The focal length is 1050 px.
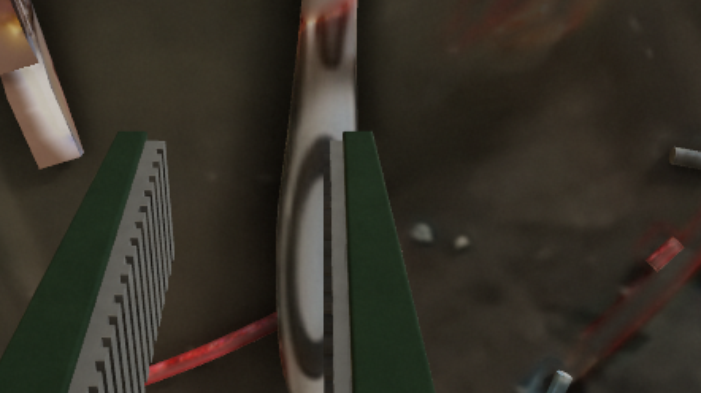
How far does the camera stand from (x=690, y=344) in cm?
22.8

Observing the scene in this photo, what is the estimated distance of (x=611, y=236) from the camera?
0.223 metres

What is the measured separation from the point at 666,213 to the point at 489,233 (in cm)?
3.7

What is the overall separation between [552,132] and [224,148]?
6.8cm

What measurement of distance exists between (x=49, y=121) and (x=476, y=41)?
8.8 cm

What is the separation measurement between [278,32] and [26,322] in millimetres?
106

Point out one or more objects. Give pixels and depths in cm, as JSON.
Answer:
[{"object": "brown clothespin", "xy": [0, 13], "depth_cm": 19.8}, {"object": "red wire", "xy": [184, 358], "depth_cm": 22.3}]

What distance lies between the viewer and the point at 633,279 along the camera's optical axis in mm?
225

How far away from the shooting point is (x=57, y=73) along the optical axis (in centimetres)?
21.5

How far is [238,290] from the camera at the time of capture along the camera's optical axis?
0.735 feet

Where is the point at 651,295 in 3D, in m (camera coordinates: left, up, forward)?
(-0.064, -0.021, 0.226)

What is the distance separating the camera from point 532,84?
0.217 metres

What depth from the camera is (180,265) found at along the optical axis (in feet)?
0.731

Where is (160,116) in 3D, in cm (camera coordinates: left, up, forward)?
(3.9, 1.7, 21.7)

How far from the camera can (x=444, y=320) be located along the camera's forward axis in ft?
0.742

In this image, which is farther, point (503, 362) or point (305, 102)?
point (503, 362)
